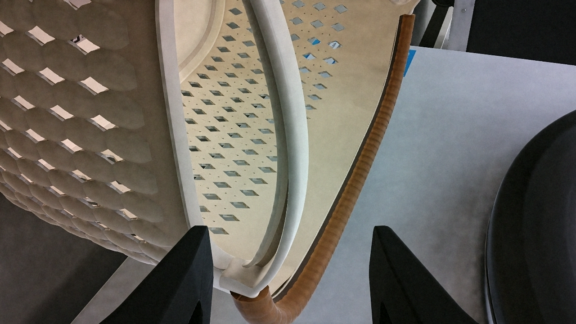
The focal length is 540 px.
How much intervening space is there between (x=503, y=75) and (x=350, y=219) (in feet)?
0.844

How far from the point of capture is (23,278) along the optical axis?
28.8cm

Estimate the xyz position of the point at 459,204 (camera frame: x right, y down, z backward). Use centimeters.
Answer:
(11.1, 2.7, -35.1)

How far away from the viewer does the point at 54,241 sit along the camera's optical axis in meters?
0.305

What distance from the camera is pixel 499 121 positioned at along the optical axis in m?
0.436

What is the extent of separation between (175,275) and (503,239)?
23.7 centimetres

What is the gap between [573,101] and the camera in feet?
1.511

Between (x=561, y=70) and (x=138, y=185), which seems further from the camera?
(x=561, y=70)

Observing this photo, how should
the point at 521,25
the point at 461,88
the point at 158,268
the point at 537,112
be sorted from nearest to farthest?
the point at 158,268
the point at 537,112
the point at 461,88
the point at 521,25

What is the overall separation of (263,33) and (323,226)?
17.8cm

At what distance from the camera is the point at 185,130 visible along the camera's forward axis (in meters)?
0.151

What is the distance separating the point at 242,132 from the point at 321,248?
0.112 meters

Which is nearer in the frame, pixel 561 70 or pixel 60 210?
pixel 60 210

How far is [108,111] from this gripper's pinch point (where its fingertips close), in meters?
0.078

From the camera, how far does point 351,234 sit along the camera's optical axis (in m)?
0.331

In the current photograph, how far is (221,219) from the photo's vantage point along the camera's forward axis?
27.4 centimetres

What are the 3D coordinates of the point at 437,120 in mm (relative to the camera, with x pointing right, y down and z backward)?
(121, -34, -439)

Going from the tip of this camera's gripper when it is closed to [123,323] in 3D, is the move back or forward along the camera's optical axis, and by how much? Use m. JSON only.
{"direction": "back", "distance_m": 0.039}

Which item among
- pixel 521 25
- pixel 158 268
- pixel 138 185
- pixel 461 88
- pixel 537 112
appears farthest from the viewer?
pixel 521 25

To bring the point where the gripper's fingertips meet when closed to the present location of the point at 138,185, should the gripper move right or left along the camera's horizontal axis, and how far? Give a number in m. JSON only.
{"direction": "left", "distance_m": 0.048}

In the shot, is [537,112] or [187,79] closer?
[187,79]

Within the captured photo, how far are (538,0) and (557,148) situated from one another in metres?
0.801

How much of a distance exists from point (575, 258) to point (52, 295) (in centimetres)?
28.6

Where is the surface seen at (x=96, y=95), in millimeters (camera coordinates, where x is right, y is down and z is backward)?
(-56, -19, -158)

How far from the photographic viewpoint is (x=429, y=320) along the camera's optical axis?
7.3 centimetres

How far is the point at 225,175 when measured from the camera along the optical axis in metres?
0.308

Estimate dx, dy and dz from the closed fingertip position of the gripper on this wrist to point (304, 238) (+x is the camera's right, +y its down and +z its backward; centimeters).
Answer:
(0.8, 2.0, -15.6)
